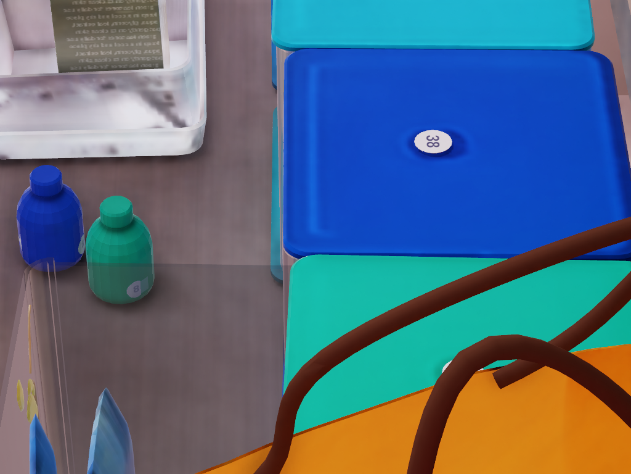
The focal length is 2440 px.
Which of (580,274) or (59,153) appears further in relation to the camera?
(59,153)

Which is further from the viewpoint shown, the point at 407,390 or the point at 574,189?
the point at 574,189

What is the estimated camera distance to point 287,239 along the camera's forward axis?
819 millimetres

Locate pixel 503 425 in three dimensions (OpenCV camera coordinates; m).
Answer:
(0.048, 0.049, 0.627)

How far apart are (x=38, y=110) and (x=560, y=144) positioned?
10.62 inches

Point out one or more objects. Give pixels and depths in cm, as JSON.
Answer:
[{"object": "blue pouch", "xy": [113, 427], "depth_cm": 81.4}]

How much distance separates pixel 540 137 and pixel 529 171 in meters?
0.020

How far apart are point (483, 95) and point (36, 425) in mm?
214

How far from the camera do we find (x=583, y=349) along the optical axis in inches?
30.57

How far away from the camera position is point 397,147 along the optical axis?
0.859 m

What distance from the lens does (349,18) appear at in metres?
0.919

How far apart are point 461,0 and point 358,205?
13.1cm

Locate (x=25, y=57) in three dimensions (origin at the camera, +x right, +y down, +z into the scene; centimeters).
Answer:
(-13.0, -8.0, 109.1)

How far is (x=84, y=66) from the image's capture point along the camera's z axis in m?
1.034

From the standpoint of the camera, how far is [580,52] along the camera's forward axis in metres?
0.903

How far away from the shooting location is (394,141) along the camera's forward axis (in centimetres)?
86.2

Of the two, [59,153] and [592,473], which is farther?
[59,153]

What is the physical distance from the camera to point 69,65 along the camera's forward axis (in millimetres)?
1034
